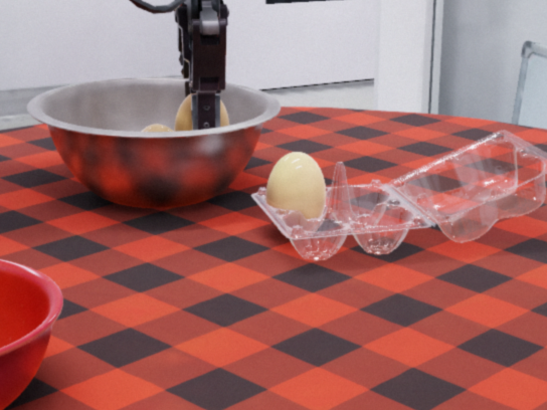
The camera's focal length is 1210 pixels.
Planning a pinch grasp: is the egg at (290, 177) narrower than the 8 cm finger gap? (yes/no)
yes
